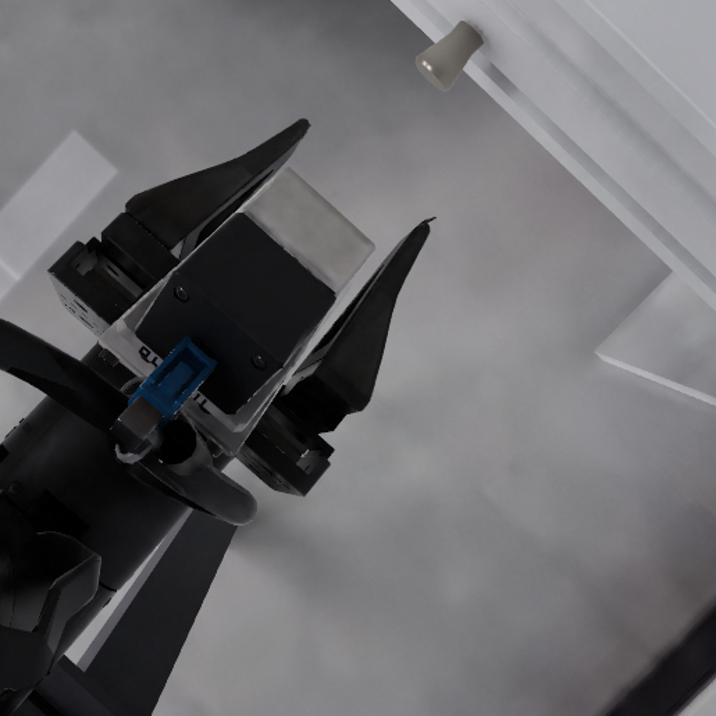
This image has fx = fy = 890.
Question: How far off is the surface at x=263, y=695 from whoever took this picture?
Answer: 1052 millimeters

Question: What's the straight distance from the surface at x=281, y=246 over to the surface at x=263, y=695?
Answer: 959 millimeters

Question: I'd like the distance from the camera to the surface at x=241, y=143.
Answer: 983 millimeters

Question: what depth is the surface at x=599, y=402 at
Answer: 1014 millimeters

